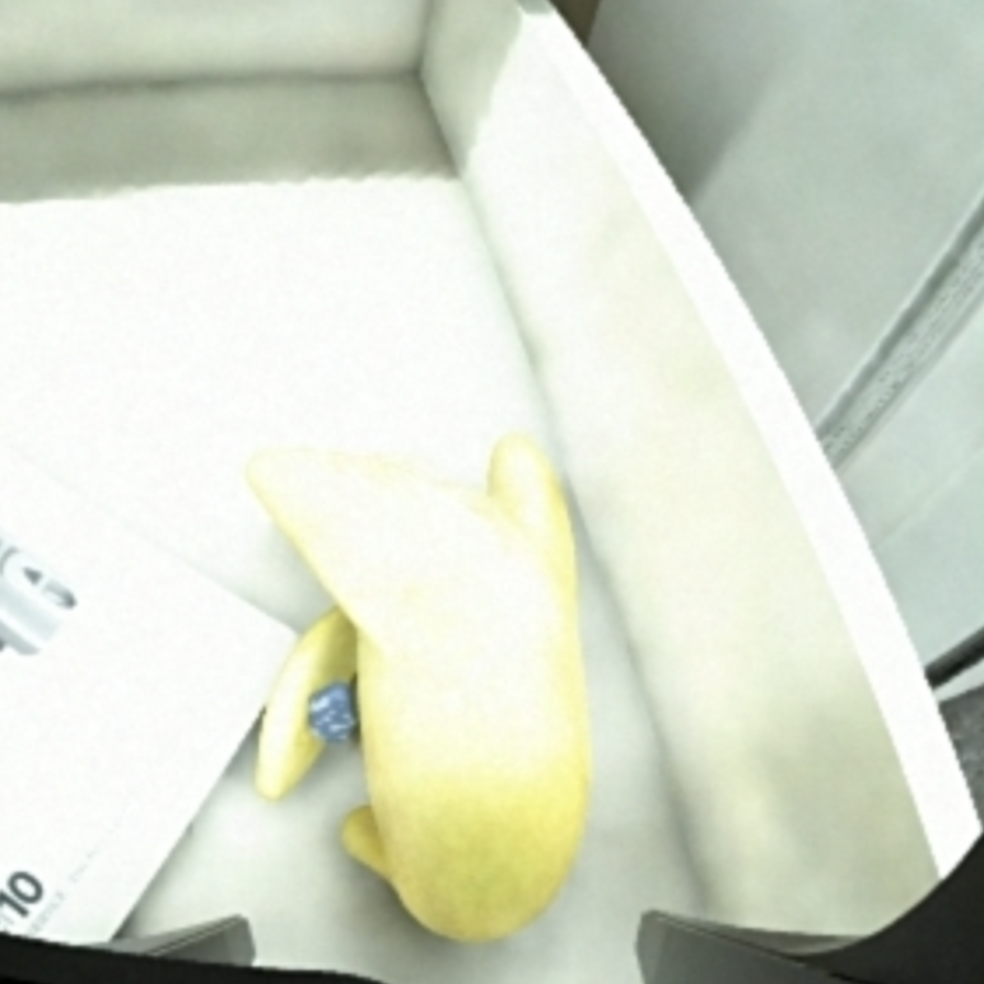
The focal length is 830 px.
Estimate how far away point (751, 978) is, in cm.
8.7
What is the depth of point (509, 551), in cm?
17.8
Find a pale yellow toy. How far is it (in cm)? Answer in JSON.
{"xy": [492, 814], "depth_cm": 14.8}
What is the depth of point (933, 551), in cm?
30.1
